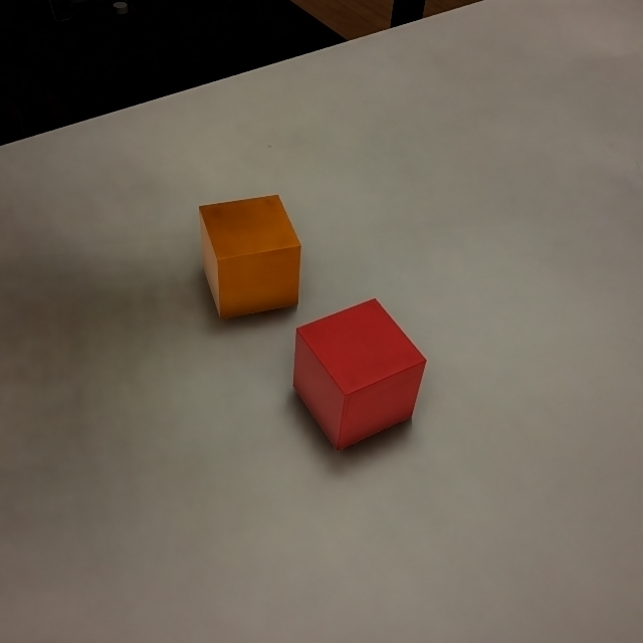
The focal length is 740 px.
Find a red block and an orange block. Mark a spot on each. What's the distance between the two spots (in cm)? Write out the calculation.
Red block: pixel (363, 389), depth ≈ 29.2 cm
Orange block: pixel (245, 251), depth ≈ 33.9 cm
Gap in the image plane ≈ 7.9 cm
Depth gap = 33.9 - 29.2 = 4.7 cm
Total distance = sqrt(gap in the image plane^2 + depth gap^2) = sqrt(7.9^2 + 4.7^2) = 9.2 cm
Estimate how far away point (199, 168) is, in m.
0.45
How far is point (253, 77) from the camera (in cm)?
52.1
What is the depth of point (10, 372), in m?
0.33
